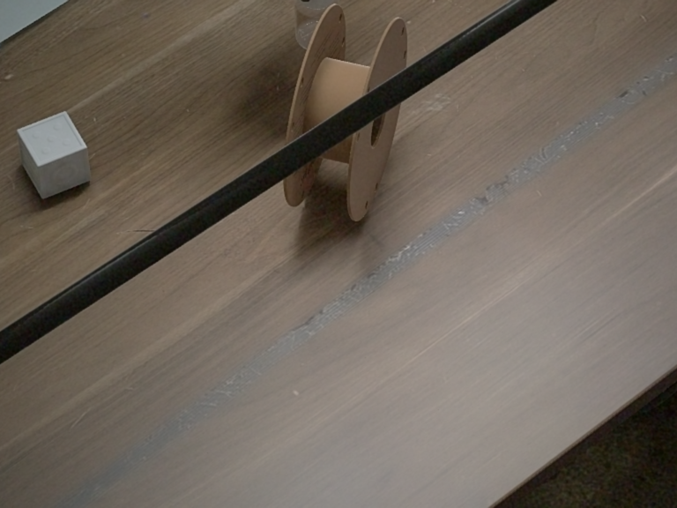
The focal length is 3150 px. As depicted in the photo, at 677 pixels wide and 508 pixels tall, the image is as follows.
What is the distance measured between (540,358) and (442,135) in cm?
28.6

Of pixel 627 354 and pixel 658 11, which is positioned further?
pixel 658 11

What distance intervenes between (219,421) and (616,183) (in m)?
0.47

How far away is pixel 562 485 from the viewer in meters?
3.90

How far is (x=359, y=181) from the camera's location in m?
2.98

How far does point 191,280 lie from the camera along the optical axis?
9.935ft

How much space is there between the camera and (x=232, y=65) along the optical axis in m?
3.19

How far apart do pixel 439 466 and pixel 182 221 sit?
891 mm

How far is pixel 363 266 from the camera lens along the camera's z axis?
9.957 ft

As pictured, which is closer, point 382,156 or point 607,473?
point 382,156

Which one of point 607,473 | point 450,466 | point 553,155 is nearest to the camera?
point 450,466

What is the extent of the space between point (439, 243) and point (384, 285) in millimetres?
73

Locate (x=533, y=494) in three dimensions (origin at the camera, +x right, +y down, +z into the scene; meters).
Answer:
(0.241, 0.297, 3.889)

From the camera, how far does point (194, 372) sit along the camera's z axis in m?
2.96

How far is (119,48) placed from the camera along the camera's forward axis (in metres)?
3.21

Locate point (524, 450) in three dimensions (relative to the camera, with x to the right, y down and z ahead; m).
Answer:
(0.172, 0.181, 2.905)

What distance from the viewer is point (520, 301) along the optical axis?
3.01 metres
